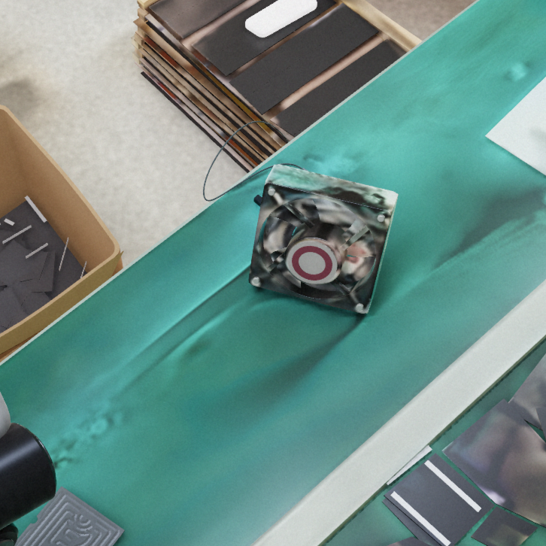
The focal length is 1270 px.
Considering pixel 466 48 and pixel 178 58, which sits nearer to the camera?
pixel 466 48

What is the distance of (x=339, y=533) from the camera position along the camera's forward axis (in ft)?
3.818

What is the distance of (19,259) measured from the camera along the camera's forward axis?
206.8 cm

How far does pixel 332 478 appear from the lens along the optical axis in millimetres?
1180

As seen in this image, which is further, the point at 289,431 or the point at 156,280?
the point at 156,280

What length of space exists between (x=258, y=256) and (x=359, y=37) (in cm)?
104.0

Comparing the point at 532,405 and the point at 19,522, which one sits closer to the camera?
the point at 19,522

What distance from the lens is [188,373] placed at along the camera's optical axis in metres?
1.232

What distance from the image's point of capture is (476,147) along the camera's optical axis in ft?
4.546

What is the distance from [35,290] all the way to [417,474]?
1.011 m

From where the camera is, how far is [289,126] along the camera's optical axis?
210.1 cm

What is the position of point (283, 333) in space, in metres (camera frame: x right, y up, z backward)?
(0.011, -0.060, -1.259)

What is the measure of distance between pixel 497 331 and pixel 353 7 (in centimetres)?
109.9

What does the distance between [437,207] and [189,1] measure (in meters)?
1.030

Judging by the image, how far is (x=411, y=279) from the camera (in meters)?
1.297

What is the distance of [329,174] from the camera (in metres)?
1.361

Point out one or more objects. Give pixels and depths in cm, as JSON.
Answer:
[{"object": "fan", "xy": [320, 266], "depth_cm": 122.6}]

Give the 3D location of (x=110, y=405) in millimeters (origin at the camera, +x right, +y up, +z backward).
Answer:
(-155, -127, -1211)
